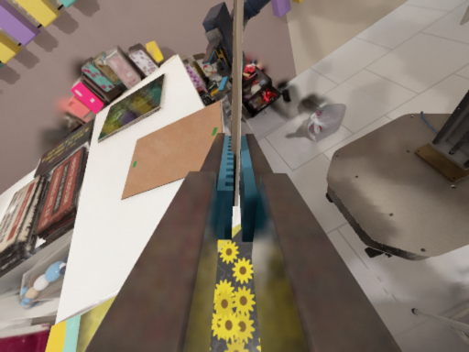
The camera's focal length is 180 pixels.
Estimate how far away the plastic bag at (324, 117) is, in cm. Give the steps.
Real size ≈ 20.8 cm
Endpoints: (317, 110), (337, 130)
Apparent size = √((337 − 317)² + (130 − 110)²) = 28 px
Depth = focal length × real size ÷ apparent size = 180 × 20.8 ÷ 28 = 133.7 cm
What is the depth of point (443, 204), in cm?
66.8
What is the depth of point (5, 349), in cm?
105.8
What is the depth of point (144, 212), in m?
0.41
